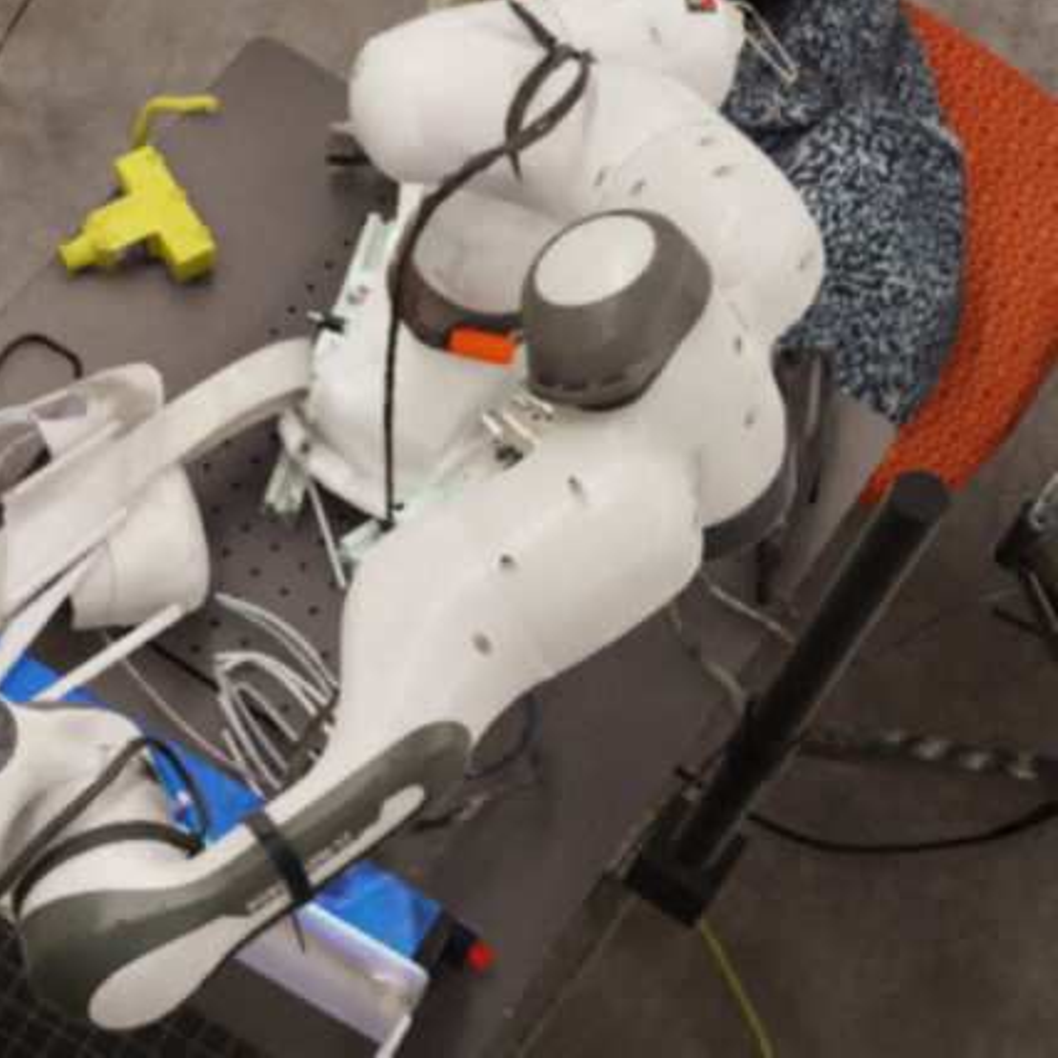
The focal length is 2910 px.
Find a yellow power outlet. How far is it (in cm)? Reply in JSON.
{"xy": [149, 211], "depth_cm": 219.6}
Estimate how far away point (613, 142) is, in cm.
168.5
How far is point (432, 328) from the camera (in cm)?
199.4
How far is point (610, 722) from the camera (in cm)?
207.0
